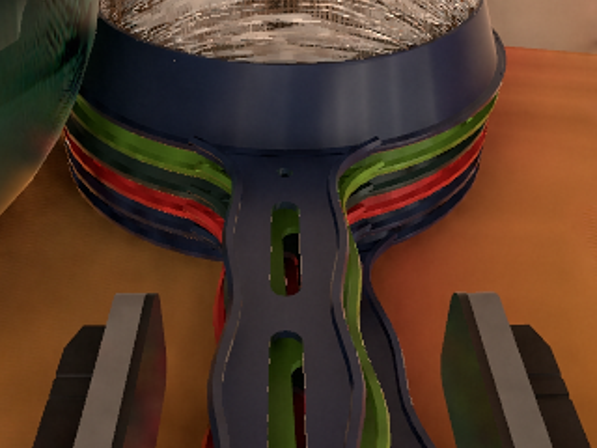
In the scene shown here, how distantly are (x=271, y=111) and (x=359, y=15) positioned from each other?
0.034 meters

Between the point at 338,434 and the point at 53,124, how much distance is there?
108 mm

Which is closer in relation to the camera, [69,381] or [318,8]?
[69,381]

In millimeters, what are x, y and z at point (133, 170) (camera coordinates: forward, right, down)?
(227, -48, -16)

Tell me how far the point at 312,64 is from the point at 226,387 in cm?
9.4

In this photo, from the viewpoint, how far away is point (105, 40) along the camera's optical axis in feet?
0.736

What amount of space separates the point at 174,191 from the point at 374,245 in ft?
0.203

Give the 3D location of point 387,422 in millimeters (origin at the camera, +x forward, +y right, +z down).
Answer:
(148, 16, 37)

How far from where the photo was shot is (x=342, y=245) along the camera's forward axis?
177 millimetres

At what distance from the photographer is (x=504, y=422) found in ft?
0.356

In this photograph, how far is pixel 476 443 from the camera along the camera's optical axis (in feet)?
0.389

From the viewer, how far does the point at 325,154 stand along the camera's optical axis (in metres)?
0.210

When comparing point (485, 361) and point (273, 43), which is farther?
point (273, 43)

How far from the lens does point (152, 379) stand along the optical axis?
12.6 centimetres

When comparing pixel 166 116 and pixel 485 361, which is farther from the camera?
pixel 166 116

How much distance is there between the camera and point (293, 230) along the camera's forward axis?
198 millimetres

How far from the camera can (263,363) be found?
152 mm
